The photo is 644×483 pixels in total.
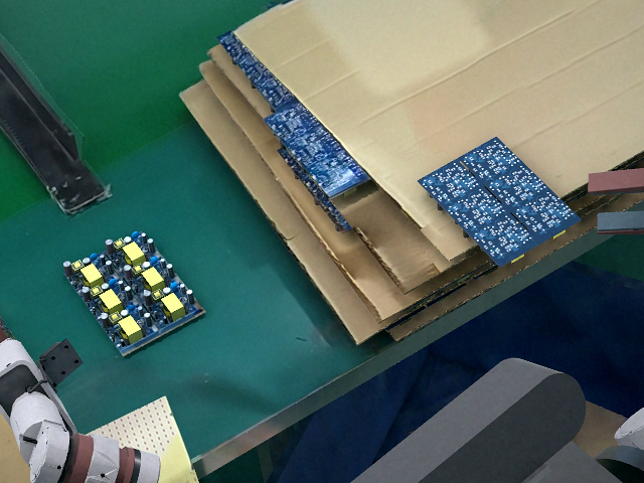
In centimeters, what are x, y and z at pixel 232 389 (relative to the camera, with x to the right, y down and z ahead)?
(-8.7, 14.5, 183.8)

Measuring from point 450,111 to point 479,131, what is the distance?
0.041m

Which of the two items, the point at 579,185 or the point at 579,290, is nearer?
the point at 579,185

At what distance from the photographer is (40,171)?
2.031m

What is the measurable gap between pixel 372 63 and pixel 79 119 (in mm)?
349

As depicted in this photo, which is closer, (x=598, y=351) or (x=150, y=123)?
(x=150, y=123)

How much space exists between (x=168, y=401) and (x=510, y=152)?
0.414m

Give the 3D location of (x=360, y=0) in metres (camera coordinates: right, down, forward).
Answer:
(0.042, -0.260, 2.031)

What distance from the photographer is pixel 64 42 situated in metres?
2.174

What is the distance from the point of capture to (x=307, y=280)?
6.292 ft

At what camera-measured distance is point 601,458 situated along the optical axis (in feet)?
4.109

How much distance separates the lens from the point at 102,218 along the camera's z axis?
199.6 cm

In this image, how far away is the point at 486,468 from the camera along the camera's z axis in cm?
100.3

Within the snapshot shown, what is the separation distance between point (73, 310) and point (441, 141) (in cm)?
41.1

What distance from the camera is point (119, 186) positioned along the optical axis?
2023 mm

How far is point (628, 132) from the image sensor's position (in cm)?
187.6

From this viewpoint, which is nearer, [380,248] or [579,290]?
[380,248]
